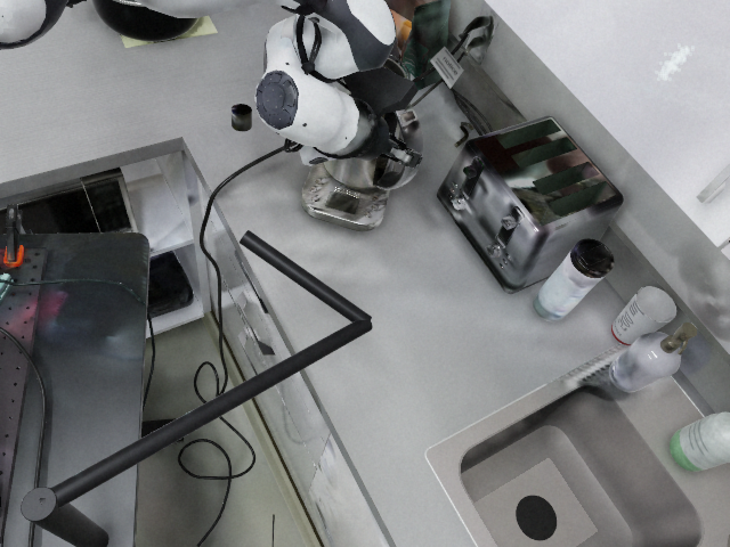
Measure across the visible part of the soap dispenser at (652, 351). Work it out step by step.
Physical size ≈ 7.6 cm
Endpoints: (644, 334), (664, 376)
Size in the image = √((664 - 644)² + (376 - 334)²) = 47 px
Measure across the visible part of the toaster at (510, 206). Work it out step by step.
Physical size ≈ 27.1 cm
Endpoints: (467, 239), (584, 151)
Size in the image = √((584 - 467)² + (239 - 151)²) = 146 px
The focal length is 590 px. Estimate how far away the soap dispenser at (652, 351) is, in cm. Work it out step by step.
Depth = focal length · physical size / size in the image = 590 · 7.6 / 47 = 95.4 cm
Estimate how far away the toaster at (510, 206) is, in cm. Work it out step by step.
Depth = focal length · physical size / size in the image = 590 · 27.1 / 146 = 109.5 cm
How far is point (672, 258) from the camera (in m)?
1.06
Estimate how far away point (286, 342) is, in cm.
103.4
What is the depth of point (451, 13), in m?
1.36
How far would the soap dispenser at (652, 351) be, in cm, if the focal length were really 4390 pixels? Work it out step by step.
Depth = focal length · physical size / size in the image = 4390 · 7.6 / 47 = 709.9 cm
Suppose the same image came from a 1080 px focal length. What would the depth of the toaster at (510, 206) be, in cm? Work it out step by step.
Depth = focal length · physical size / size in the image = 1080 · 27.1 / 146 = 200.5 cm
